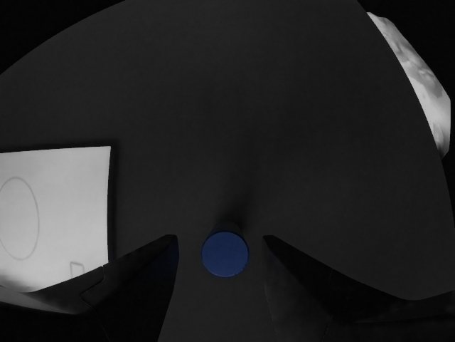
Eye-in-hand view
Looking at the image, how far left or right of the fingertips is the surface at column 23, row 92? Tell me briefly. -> Around 176 millimetres left.
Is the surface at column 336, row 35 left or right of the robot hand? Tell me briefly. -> Right for the surface at column 336, row 35.
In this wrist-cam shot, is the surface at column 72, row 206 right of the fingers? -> no
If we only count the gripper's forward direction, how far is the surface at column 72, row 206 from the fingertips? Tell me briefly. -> Around 34 millimetres forward.
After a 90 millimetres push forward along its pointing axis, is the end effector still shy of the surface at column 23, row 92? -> no
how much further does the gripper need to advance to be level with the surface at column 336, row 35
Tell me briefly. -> About 83 millimetres along the axis.
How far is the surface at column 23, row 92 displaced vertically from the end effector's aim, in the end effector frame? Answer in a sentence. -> Moving 86 millimetres up aligns it.
